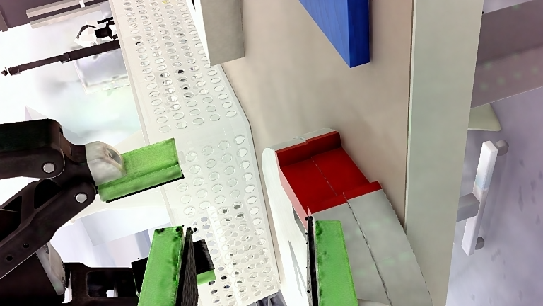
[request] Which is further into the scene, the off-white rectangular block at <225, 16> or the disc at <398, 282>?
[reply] The off-white rectangular block, by depth.
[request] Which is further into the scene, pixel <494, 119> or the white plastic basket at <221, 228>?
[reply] Pixel <494, 119>, by depth.
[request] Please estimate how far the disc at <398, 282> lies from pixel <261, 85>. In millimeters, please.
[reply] Looks like 199 millimeters.
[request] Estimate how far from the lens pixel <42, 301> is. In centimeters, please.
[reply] 28.7 centimeters or so.
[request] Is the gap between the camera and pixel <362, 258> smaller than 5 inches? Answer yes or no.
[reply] no
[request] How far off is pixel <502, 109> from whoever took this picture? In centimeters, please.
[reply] Depth: 186.2 centimeters.
